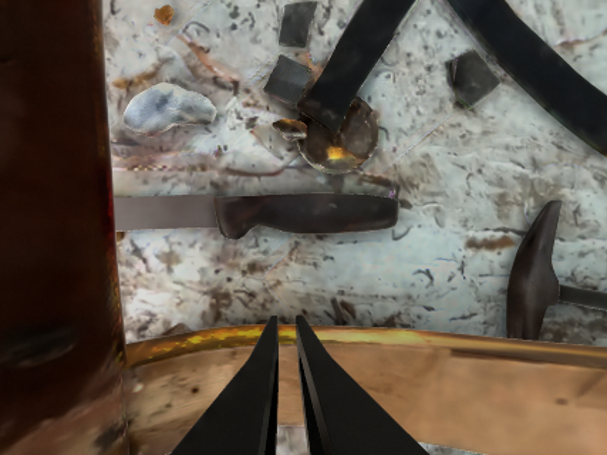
dist the dark grey scrap at pixel (280,86) to the black strap at pixel (484,24)? Roughly is fine. Answer in a sentence.

As the crow flies, the dark grey scrap at pixel (280,86) to the black strap at pixel (484,24) is 7 inches.

At what distance from the camera does the dark grey scrap at pixel (280,86) appear? Roughly is fine. Answer in a sentence.

The scene depth at the dark grey scrap at pixel (280,86) is 8 inches.

Check whether the distance from the camera to the spot at (542,157) exceeds 4.1 inches. Yes or no?

yes

Distance of the black strap at pixel (484,24) from the lens? Roughly is fine. Answer in a sentence.

From the lens, the black strap at pixel (484,24) is about 8 inches away.

How far off is the kitchen knife at pixel (272,211) from whoever took this picture? Roughly is fine. Answer in a sentence.

From the viewpoint of this photo, the kitchen knife at pixel (272,211) is 7 inches away.

So how far away from us is the hammer at pixel (528,279) in this picture? Roughly is fine. Answer in a sentence.

The scene depth at the hammer at pixel (528,279) is 8 inches.

What distance separates the spot at (41,142) from the camera? Roughly is fine. Answer in a sentence.

Along the camera's viewing axis, the spot at (41,142) is 4 inches out.

